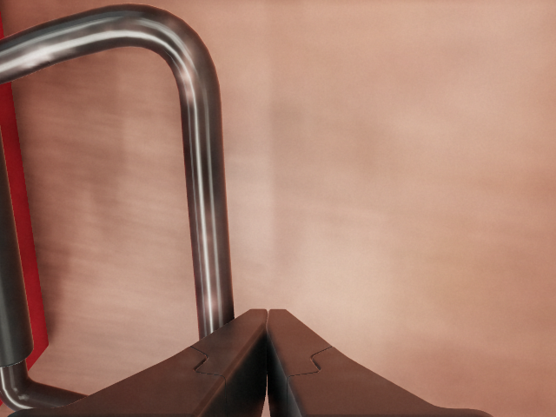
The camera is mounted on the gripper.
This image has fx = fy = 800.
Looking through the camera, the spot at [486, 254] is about 20 centimeters away.
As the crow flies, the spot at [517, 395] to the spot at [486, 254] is 4 centimeters.
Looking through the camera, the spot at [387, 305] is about 21 centimeters away.
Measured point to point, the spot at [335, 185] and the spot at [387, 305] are 4 centimeters apart.
